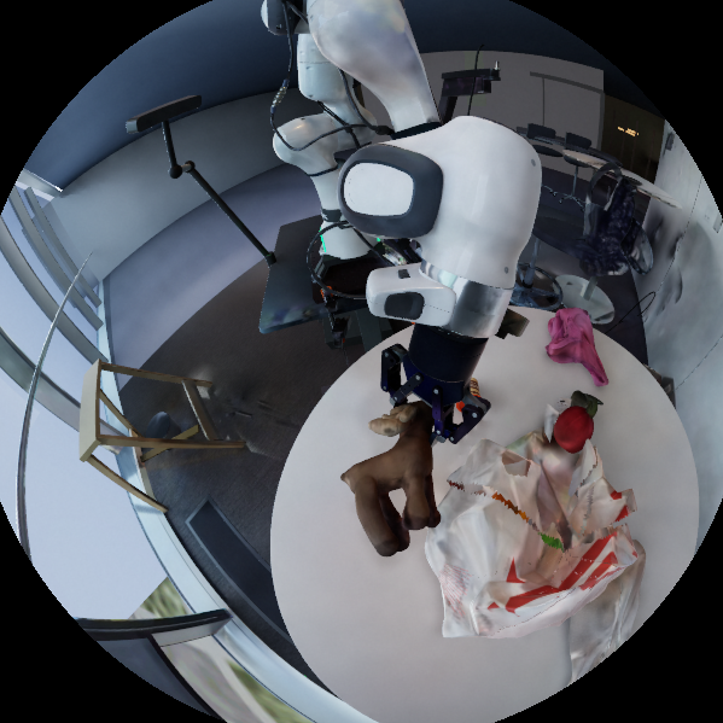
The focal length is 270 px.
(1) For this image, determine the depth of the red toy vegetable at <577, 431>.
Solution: 332 mm
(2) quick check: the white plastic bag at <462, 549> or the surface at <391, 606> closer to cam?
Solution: the white plastic bag at <462, 549>
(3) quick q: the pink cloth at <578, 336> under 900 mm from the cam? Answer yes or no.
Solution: yes
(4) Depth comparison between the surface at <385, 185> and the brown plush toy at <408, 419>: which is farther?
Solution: the brown plush toy at <408, 419>
